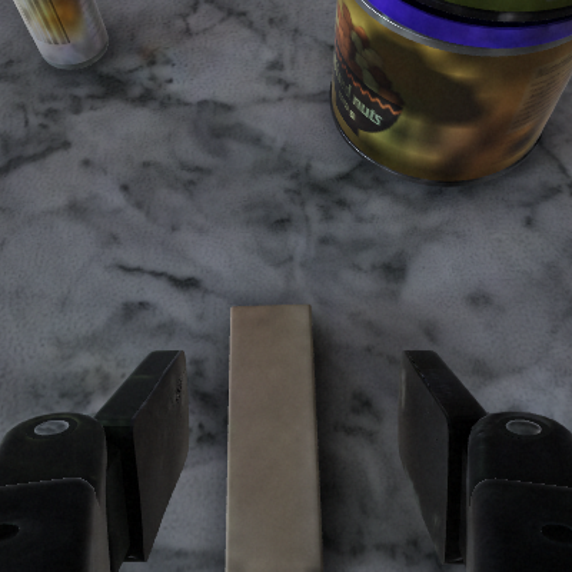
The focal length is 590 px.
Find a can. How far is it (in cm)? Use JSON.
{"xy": [501, 97], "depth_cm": 18.0}
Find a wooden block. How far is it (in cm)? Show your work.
Location: (279, 396)
Endpoints: (227, 438), (317, 438)
Size in the image = 317 - 227 = 90 px
Physical size ≈ 2.5 cm
Depth = focal length · physical size / size in the image = 590 · 2.5 / 90 = 16.4 cm
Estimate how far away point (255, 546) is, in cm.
15.3
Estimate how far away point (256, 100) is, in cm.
24.0
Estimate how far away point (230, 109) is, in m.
0.238
